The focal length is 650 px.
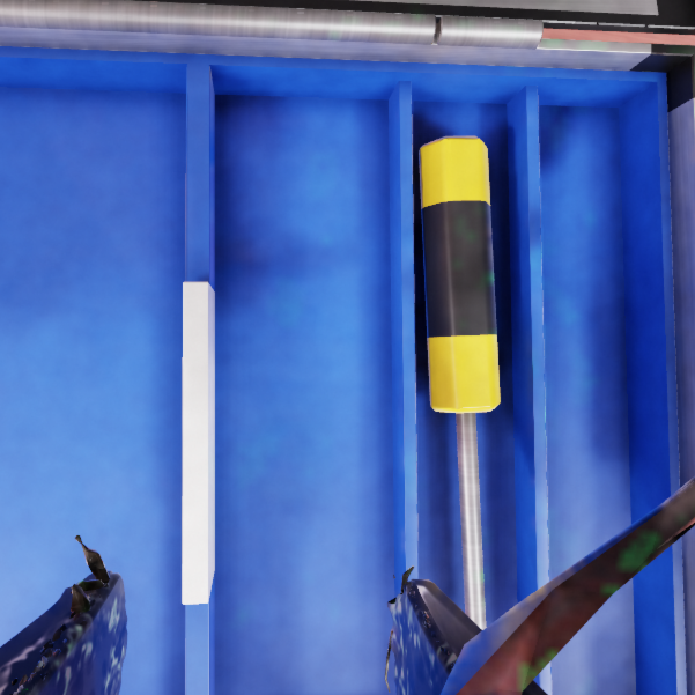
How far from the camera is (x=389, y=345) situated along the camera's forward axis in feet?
0.52

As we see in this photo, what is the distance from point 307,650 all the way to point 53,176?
0.12 meters

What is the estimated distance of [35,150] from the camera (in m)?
0.15

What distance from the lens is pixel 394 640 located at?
0.317 ft

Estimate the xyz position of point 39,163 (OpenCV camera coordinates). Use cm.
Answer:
(-7.1, -4.2, 14.7)

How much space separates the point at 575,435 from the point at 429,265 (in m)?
0.06

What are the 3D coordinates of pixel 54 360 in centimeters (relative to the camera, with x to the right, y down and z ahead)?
(-6.7, 0.3, 14.7)

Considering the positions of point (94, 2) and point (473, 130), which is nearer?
point (94, 2)

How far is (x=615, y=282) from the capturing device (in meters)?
0.17

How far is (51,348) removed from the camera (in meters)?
0.15

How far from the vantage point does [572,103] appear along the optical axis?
0.16 m

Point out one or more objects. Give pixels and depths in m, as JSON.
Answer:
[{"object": "screwdriver", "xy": [444, 162], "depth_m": 0.145}]

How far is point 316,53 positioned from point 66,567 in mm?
126

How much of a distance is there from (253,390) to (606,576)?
0.09 meters

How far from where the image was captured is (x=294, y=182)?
0.508 ft

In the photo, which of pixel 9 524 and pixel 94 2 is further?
pixel 9 524

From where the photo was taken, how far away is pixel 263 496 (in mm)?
153
